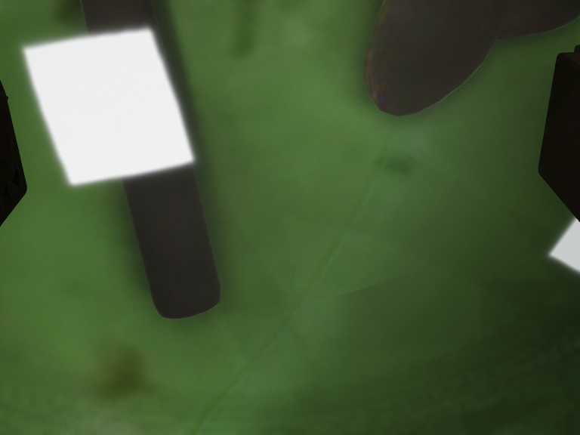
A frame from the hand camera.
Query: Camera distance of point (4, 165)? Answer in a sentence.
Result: The camera is 9 cm from point (4, 165).
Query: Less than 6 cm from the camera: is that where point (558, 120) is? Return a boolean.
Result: False
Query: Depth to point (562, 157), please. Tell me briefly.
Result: Maybe 9 cm.
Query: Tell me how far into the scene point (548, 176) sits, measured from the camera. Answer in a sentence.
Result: I'd say 10 cm.
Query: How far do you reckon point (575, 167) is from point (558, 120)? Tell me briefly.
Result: Somewhere around 1 cm.
